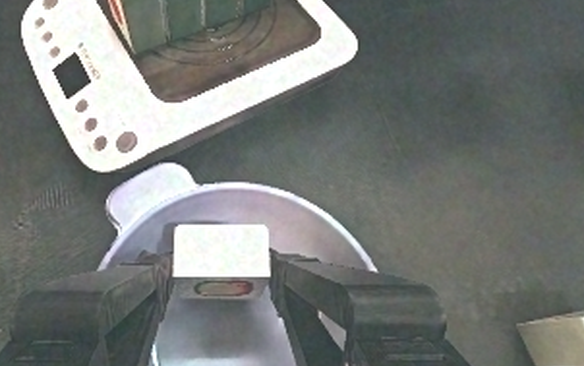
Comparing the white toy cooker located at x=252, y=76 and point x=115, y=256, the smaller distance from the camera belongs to point x=115, y=256.
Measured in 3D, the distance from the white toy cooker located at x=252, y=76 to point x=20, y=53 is 177mm.
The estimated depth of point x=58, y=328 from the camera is 59mm.
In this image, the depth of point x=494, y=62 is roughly 299mm.
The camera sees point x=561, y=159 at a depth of 266mm.
